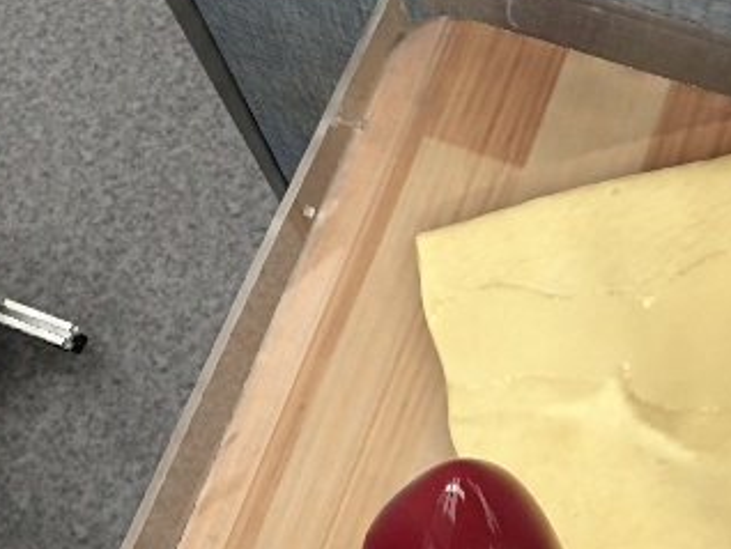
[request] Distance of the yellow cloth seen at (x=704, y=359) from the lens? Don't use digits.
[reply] Two hundred forty-two millimetres
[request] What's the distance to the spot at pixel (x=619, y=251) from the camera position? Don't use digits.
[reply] Two hundred fifty-two millimetres
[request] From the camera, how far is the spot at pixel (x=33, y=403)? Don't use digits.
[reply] Nine hundred six millimetres
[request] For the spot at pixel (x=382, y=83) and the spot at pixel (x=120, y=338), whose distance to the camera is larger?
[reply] The spot at pixel (x=120, y=338)
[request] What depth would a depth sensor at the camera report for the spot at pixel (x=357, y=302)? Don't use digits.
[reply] Two hundred sixty-eight millimetres
